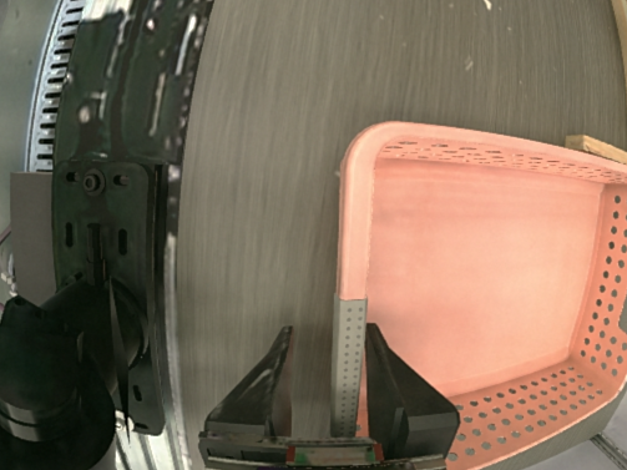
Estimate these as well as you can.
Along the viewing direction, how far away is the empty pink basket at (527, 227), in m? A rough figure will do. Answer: 0.22 metres.
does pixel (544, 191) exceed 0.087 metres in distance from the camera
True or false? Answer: True.
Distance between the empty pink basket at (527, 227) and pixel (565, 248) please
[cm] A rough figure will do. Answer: 6 centimetres.
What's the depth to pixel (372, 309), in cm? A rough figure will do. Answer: 21 centimetres.
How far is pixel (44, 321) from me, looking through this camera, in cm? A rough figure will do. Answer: 9 centimetres.
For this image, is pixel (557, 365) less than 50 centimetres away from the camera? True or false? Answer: True.
